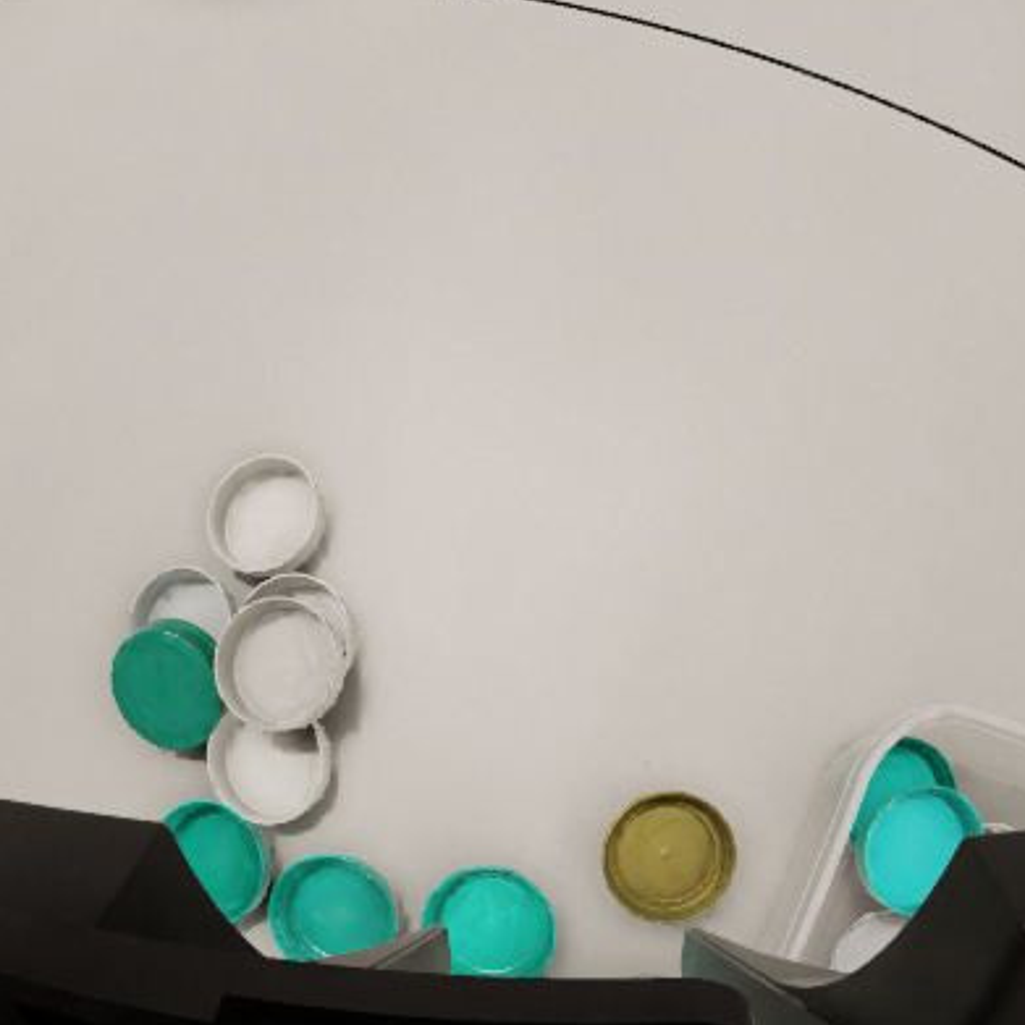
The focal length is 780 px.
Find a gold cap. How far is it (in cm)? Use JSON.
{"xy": [659, 840], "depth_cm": 23.4}
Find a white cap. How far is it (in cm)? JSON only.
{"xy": [242, 517], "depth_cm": 24.7}
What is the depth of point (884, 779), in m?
0.237
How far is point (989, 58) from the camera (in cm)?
31.0
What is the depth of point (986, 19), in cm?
31.8
